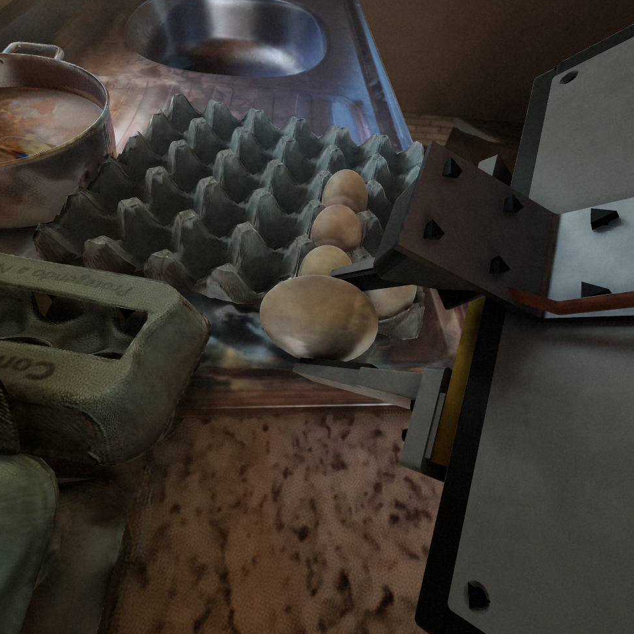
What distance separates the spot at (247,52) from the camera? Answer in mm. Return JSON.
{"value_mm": 883}

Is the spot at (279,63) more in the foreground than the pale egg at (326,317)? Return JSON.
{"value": false}

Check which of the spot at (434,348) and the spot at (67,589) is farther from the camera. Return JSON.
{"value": "spot at (434,348)"}

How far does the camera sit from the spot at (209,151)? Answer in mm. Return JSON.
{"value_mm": 384}

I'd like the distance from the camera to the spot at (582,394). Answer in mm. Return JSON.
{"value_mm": 61}

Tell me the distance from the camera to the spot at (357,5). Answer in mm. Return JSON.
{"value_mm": 801}

